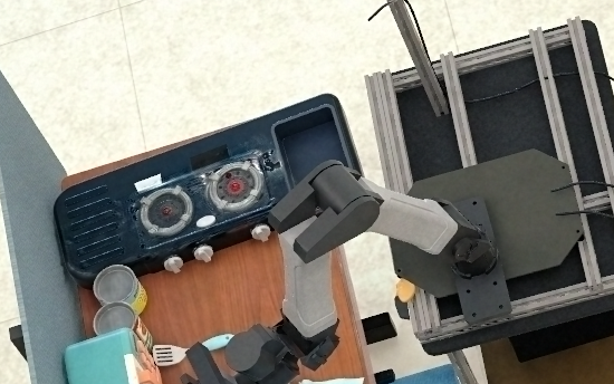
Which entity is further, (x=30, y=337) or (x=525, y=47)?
(x=525, y=47)

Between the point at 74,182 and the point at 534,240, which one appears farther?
the point at 74,182

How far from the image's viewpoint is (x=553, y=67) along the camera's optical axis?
176.12 inches

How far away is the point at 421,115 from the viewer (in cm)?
449.3

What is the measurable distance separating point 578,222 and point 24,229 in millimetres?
802

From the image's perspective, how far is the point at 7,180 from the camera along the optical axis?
14.006 feet

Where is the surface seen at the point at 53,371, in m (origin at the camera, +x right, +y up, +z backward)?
(-0.359, -0.253, -4.171)

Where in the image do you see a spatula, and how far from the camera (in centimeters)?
[179, 355], 434.7 centimeters

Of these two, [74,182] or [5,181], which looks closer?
[5,181]

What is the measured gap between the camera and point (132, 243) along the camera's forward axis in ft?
14.496

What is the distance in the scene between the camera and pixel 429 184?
4.356 m

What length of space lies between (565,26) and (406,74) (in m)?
0.253

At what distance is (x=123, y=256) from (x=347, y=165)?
14.27 inches

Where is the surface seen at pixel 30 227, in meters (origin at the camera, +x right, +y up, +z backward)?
(-0.405, -0.052, -4.324)

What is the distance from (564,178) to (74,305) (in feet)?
2.515

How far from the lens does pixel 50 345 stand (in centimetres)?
420.8

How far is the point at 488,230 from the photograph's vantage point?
427.1 cm

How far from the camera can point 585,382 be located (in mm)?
4737
